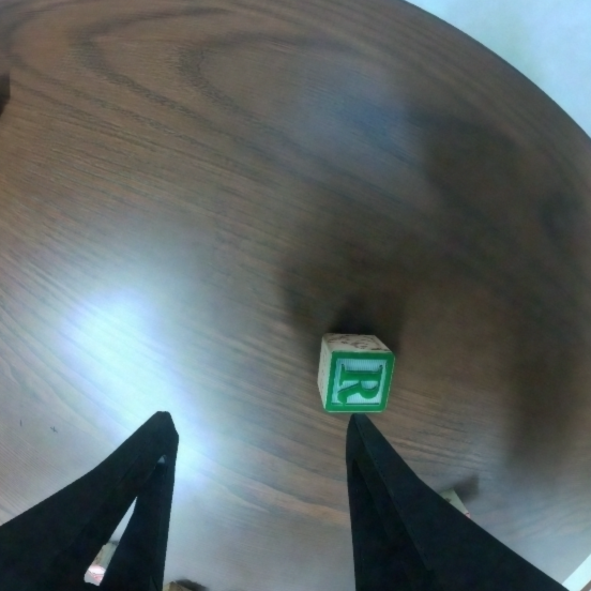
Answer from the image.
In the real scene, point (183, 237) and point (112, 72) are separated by 12 cm, point to point.
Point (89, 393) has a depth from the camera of 16 cm.
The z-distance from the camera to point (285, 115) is 15 cm.
